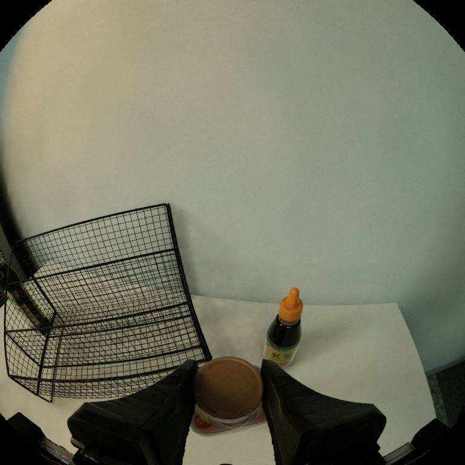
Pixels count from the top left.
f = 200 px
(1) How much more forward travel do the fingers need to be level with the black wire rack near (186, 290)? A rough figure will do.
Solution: approx. 7 in
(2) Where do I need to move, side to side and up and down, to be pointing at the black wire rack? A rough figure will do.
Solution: 2 in to the left, 1 in up
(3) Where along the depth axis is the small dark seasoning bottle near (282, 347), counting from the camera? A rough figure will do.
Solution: approx. 10 in
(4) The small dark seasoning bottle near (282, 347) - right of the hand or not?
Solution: yes
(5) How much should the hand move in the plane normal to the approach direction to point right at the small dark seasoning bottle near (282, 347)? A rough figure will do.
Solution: 3 in to the right, 3 in down
